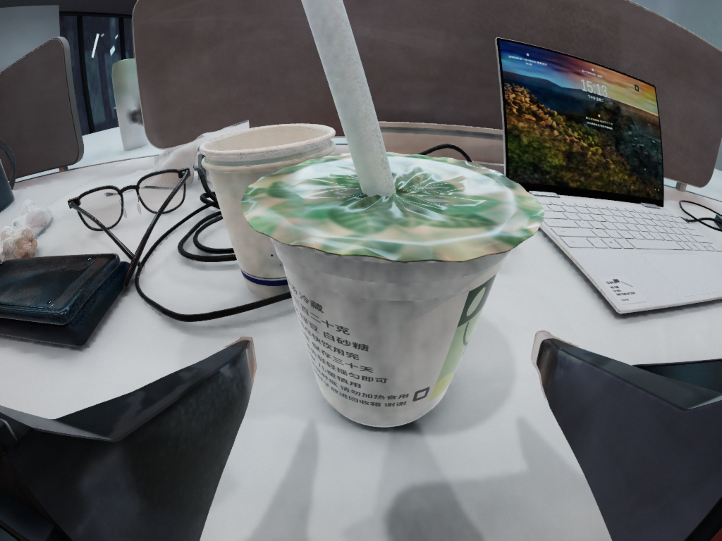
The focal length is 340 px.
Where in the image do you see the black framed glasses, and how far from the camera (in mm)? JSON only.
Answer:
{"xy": [158, 184], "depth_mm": 308}

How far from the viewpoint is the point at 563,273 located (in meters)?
0.233

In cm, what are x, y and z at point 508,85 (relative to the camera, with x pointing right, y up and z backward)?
(17.3, 21.7, -33.4)

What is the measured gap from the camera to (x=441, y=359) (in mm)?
104

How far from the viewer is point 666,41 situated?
0.345 m

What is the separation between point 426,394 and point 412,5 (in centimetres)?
53.9

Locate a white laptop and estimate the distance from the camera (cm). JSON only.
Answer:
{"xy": [620, 242], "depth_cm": 25.8}

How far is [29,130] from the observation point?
537 millimetres

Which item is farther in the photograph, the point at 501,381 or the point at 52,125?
the point at 52,125

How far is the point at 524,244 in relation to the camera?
0.270 meters

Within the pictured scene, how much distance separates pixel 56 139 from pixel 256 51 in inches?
23.14

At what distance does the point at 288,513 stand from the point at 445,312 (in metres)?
0.093

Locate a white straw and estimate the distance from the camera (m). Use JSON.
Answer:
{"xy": [321, 22], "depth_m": 0.070}

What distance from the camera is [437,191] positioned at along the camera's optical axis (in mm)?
107

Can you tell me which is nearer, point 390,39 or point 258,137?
point 258,137

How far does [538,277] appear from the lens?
0.229m

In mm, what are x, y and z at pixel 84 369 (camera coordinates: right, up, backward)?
(-161, -58, -148)

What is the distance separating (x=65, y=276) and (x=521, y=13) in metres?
0.656

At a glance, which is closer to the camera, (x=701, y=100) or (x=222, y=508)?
(x=222, y=508)

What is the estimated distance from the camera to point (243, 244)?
0.184 metres
